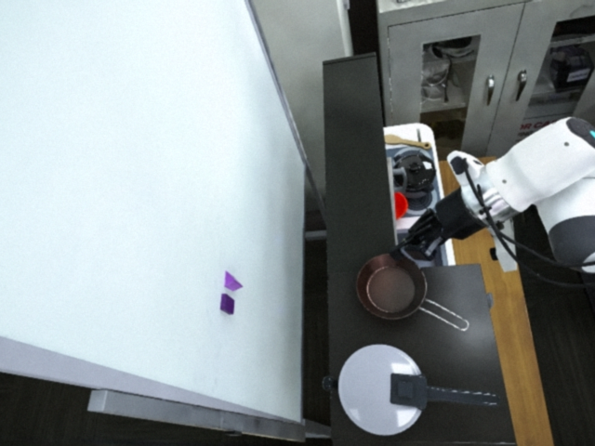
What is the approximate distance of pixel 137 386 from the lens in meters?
0.484

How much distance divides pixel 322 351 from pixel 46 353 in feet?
5.781

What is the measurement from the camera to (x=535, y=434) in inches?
55.14

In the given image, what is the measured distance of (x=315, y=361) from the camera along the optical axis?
2007 millimetres

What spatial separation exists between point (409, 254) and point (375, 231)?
5.77 inches

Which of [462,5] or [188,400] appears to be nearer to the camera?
[188,400]

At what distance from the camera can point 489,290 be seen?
1641mm

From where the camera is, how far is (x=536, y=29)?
146.4 cm

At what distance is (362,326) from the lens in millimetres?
791

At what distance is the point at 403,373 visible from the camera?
25.37 inches

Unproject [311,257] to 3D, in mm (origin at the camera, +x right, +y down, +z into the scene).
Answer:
(76, 184, 2259)

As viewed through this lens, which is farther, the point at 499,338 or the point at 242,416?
the point at 499,338

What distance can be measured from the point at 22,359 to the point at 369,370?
0.473m

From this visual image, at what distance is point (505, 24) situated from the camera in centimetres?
145.3

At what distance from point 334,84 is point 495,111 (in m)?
1.042

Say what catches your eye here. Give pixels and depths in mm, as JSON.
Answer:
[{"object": "pan", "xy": [393, 292], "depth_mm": 784}, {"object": "cabinet door", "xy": [457, 111], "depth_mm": 1830}]

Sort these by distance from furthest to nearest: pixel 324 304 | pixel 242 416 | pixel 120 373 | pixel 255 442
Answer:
pixel 324 304, pixel 255 442, pixel 242 416, pixel 120 373

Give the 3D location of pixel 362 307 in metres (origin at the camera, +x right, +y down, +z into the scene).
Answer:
(0.122, 0.158, 0.808)
